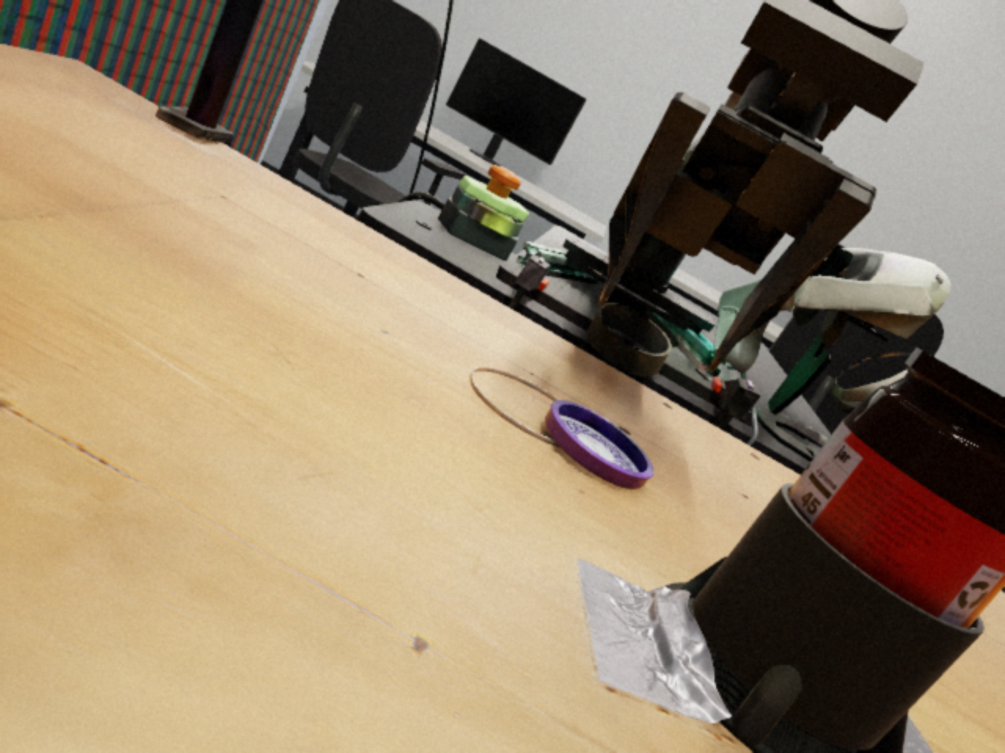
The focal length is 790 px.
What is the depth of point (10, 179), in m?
0.360
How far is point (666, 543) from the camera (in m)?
0.373
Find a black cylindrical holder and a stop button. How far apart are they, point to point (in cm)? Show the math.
Black cylindrical holder: pixel (784, 634), depth ≈ 26.2 cm
Stop button: pixel (481, 221), depth ≈ 88.9 cm
Offset in the image plane ≈ 28.6 cm
Depth offset = 88.9 - 26.2 = 62.7 cm
Straight-line distance = √(offset in the image plane² + depth offset²) = √(28.6² + 62.7²) = 68.9 cm
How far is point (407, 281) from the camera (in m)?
0.556
